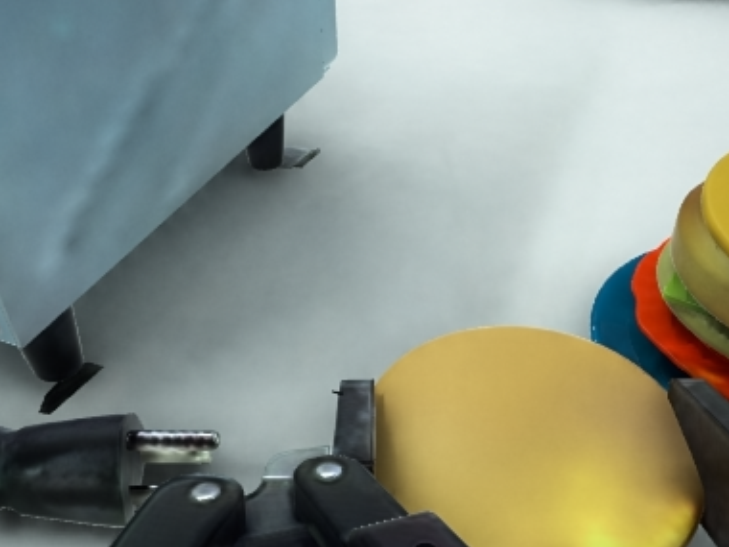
[INFO] farther target (the power cord @ (100, 480), the spot at pixel (507, 231)): The spot at pixel (507, 231).
[INFO] the burger patty @ (718, 271) depth (from camera): 170 millimeters.
[INFO] extra camera distance the spot at pixel (455, 202) compared to the spot at pixel (357, 344): 58 millimeters.
[INFO] the spot at pixel (66, 542) z-depth: 173 millimeters.
[INFO] distance from the burger patty @ (718, 271) to the power cord @ (100, 480): 143 millimeters.
[INFO] depth of the spot at pixel (566, 423): 155 millimeters.
